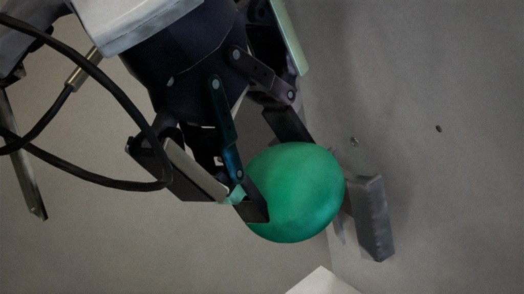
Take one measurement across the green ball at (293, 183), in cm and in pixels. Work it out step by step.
Physical size ≈ 6.3 cm
Opposite edges: (292, 243), (295, 141)
Size in the image = √((295 - 292)² + (243 - 141)²) = 102 px
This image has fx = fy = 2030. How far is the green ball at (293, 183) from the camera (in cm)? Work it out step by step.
Distance from the camera = focal length · physical size / size in the image = 2030 · 6.3 / 102 = 125.4 cm
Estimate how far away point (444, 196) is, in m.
1.287
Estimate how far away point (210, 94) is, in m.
1.170
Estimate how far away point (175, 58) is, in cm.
114.1
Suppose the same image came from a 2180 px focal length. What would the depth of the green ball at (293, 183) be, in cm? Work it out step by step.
Distance from the camera = focal length · physical size / size in the image = 2180 · 6.3 / 102 = 134.6 cm
